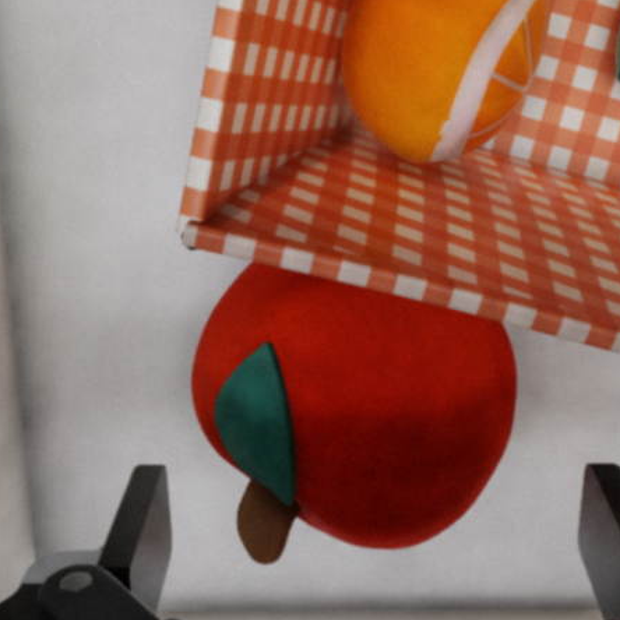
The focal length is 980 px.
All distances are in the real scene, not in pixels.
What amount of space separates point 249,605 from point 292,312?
129 millimetres

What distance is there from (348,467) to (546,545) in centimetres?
11.4

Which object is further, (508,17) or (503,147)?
(503,147)

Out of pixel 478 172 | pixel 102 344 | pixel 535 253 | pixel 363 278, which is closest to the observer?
pixel 363 278

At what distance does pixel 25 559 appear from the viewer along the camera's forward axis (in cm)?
29.5

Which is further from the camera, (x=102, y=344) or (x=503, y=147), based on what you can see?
(x=102, y=344)

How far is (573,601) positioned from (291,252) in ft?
0.601

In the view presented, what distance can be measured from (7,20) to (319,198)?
0.120 meters

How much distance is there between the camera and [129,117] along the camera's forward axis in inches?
10.69

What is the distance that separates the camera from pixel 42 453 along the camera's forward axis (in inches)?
11.64

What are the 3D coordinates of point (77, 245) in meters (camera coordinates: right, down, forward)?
(-0.066, -0.018, 0.280)

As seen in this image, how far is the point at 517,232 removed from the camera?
0.683 ft

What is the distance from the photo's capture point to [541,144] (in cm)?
26.4

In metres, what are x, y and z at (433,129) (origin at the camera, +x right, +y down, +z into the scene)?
(0.027, -0.040, 0.215)

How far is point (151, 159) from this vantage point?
0.274m

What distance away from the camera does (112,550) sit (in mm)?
169

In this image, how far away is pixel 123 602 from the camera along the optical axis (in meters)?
0.151
